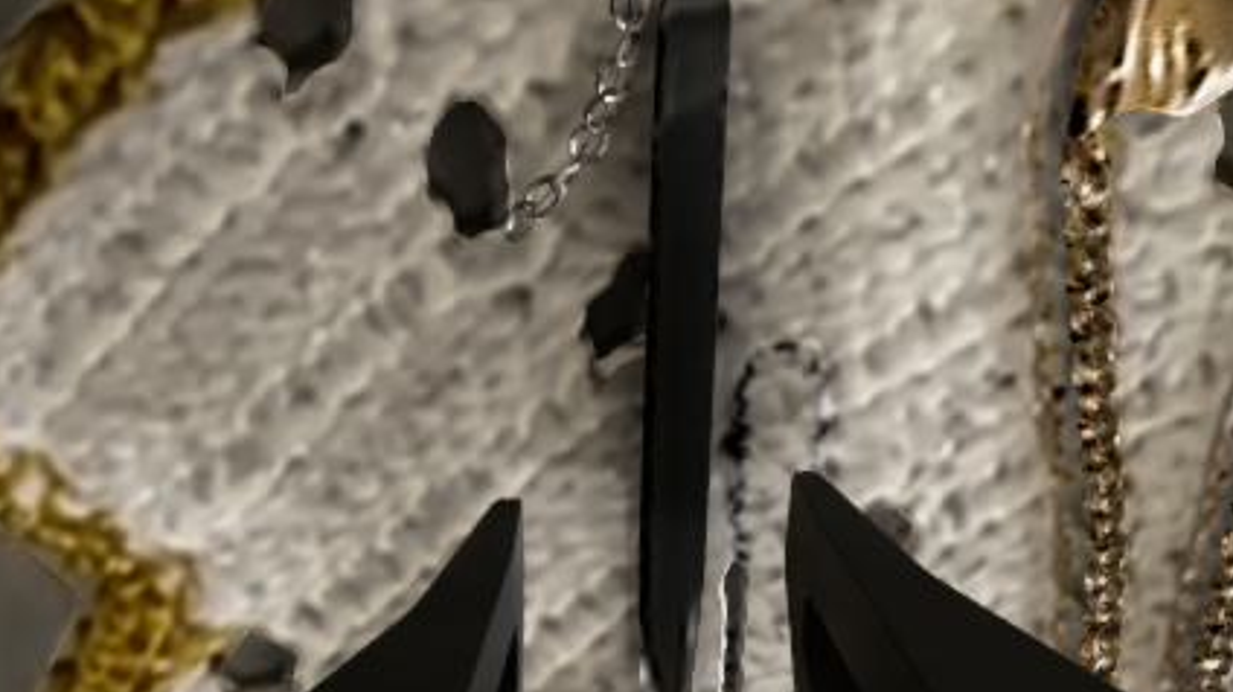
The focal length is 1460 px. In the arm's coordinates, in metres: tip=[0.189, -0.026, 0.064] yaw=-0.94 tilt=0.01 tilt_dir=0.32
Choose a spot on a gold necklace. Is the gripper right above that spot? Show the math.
Gold necklace: pixel (1153, 50)
Going straight down, the gripper lands at: (648, 428)
Gap right in the picture ≈ 0.052 m
Gap up in the picture ≈ 0.051 m
Picture right, in the arm's axes = (cos(yaw), sin(yaw)) = (cos(-0.94), sin(-0.94)) = (0.590, -0.808)
Picture up, in the arm's axes = (-sin(yaw), cos(yaw)) = (0.808, 0.590)
Move = gap right × picture right + gap up × picture up = 0.052 × (0.590, -0.808) + 0.051 × (0.808, 0.590) = (0.072, -0.012) m
New position = tip + move = (0.189, -0.026) + (0.072, -0.012) = (0.261, -0.038) m
Distance to move = √(0.072² + (-0.012)²) = 0.073 m
Lined up (within 0.02 m)? 0.073 ≥ 0.02, so no
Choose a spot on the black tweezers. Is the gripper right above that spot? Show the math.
Black tweezers: pixel (702, 77)
Going straight down, the gripper lands at: (648, 428)
Gap right in the picture ≈ 0.005 m
Gap up in the picture ≈ 0.046 m
Picture right, in the arm's axes = (cos(yaw), sin(yaw)) = (cos(-0.94), sin(-0.94)) = (0.590, -0.808)
Picture up, in the arm's axes = (-sin(yaw), cos(yaw)) = (0.808, 0.590)
Move = gap right × picture right + gap up × picture up = 0.005 × (0.590, -0.808) + 0.046 × (0.808, 0.590) = (0.040, 0.023) m
New position = tip + move = (0.189, -0.026) + (0.040, 0.023) = (0.229, -0.003) m
Distance to move = √(0.040² + 0.023²) = 0.046 m
Lined up (within 0.02 m)? 0.046 ≥ 0.02, so no
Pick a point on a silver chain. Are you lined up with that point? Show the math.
Silver chain: pixel (556, 181)
Going straight down, the gripper lands at: (648, 428)
Gap right in the picture ≈ -0.012 m
Gap up in the picture ≈ 0.033 m
Picture right, in the arm's axes = (cos(yaw), sin(yaw)) = (cos(-0.94), sin(-0.94)) = (0.590, -0.808)
Picture up, in the arm's axes = (-sin(yaw), cos(yaw)) = (0.808, 0.590)
Move = gap right × picture right + gap up × picture up = -0.012 × (0.590, -0.808) + 0.033 × (0.808, 0.590) = (0.020, 0.029) m
New position = tip + move = (0.189, -0.026) + (0.020, 0.029) = (0.209, 0.003) m
Distance to move = √(0.020² + 0.029²) = 0.035 m
Lined up (within 0.02 m)? 0.035 ≥ 0.02, so no
